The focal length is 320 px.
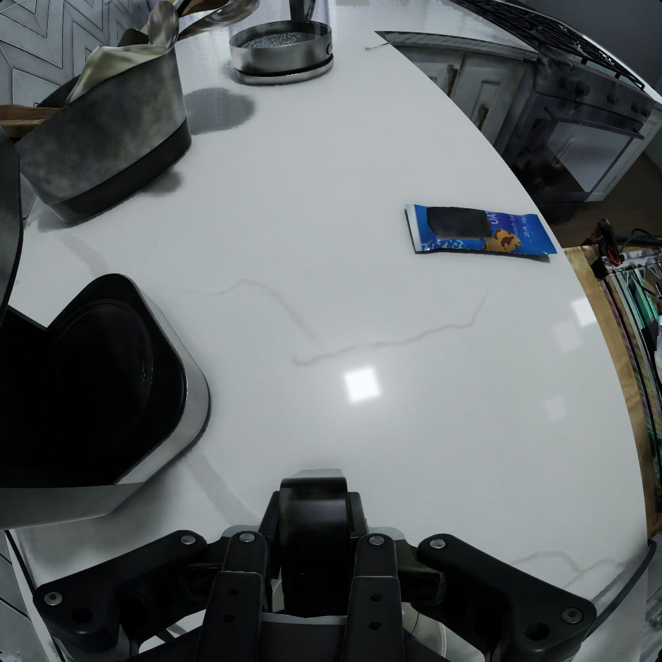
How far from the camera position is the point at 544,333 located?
23.1cm

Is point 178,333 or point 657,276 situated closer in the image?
point 178,333

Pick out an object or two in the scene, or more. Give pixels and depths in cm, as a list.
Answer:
- blue snack bar packet (500, 229): 25.2 cm
- pale utensil (124, 59): 15.9 cm
- small steel ladle (165, 33): 17.8 cm
- large spoon (210, 21): 21.3 cm

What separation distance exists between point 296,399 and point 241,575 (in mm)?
155

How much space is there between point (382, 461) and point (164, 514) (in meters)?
0.162

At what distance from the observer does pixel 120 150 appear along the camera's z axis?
0.239 metres

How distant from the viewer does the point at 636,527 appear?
6.38 inches

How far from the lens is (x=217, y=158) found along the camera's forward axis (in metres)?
0.305

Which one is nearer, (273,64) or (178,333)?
(178,333)

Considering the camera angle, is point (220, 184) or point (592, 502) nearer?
point (592, 502)

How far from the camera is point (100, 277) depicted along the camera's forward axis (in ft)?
0.652

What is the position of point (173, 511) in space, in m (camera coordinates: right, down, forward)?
(-0.113, 0.130, 0.186)

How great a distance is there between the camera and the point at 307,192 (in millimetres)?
281

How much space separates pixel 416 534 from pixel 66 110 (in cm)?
46.0

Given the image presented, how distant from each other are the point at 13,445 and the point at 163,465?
108 mm

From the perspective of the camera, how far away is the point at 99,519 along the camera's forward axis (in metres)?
0.179

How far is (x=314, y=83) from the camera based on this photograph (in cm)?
36.4

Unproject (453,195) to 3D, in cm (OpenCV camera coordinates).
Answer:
(12.0, -13.3, 28.1)
